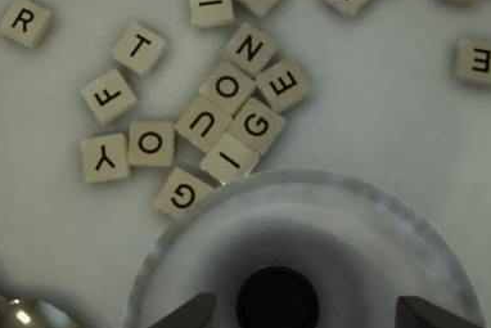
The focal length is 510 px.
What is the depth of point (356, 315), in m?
0.199
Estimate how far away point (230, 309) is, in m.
0.203
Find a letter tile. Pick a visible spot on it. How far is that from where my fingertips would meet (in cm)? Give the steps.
Where the fingertips would meet: at (306, 318), depth ≈ 10.8 cm
Letter tile: at (157, 138), depth ≈ 22.1 cm
Ahead = object depth − fingertip depth = 22.1 − 10.8 = 11.3 cm
Right of the fingertips ≈ -5.0 cm
Down from the fingertips ≈ -4.1 cm
Total distance = √(ahead² + right² + down²) = √(11.3² + (-5.0)² + (-4.1)²) = 13.0 cm
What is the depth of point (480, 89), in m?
0.226
